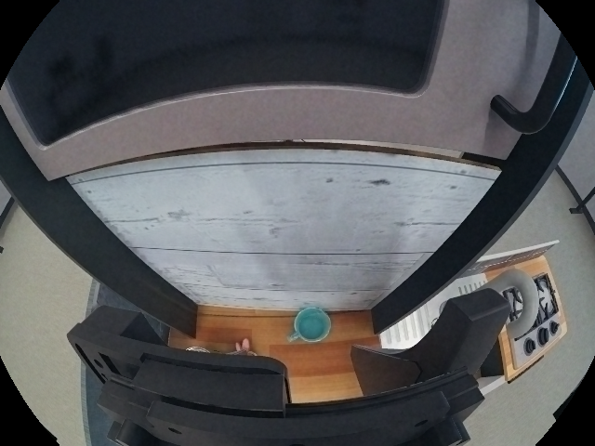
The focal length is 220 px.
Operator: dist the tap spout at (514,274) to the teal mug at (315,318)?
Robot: 33.5 cm.
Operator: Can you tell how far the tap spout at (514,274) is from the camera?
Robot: 20.3 cm.
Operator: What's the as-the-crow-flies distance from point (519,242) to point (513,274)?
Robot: 155.3 cm.
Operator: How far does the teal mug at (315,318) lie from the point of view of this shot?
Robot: 37.4 cm.
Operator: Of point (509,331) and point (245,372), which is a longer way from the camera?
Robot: Point (509,331).
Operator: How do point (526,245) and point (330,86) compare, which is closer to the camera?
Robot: Point (330,86).
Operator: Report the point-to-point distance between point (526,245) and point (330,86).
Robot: 195.3 cm.
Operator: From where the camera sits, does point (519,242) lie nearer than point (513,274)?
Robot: Nope.
